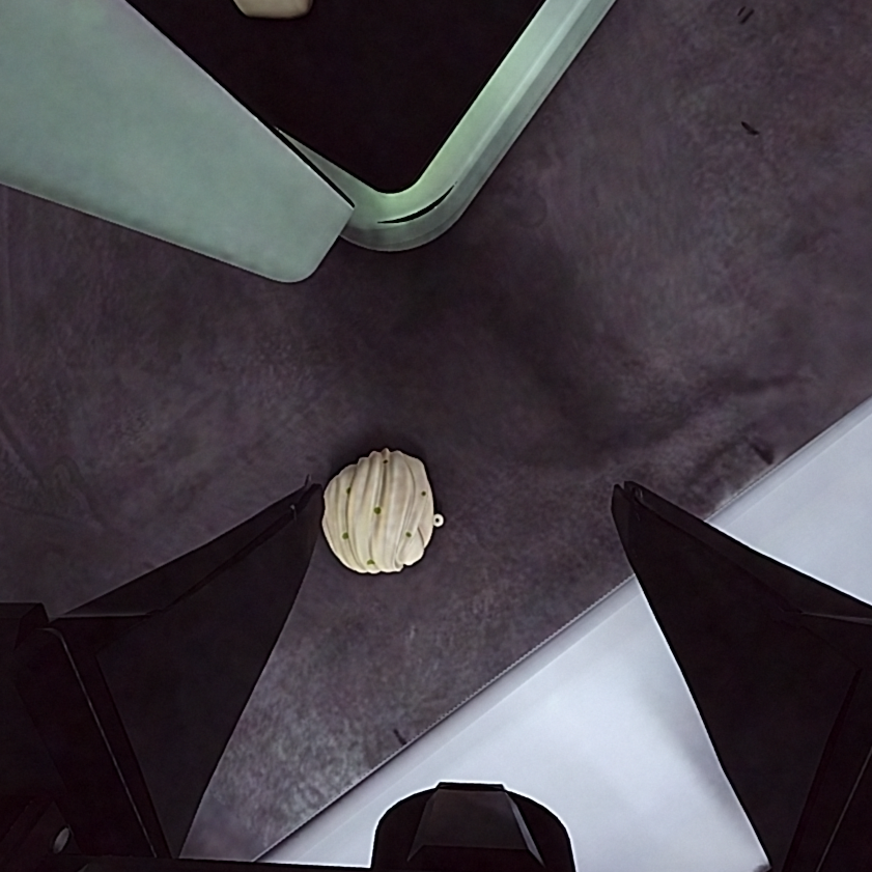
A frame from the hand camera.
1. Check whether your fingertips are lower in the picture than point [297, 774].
nope
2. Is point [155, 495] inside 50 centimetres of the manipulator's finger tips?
yep
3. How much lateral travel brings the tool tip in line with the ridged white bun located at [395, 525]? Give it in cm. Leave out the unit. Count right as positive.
-3
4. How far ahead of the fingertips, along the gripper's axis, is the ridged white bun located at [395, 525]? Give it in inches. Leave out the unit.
2
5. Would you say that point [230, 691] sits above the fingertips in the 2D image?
nope
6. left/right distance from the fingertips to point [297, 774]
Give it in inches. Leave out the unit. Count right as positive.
-3
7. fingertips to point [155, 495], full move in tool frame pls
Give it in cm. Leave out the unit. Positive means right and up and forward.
-17, -7, 10
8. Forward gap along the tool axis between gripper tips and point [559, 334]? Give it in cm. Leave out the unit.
12
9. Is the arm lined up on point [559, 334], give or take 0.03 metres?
nope
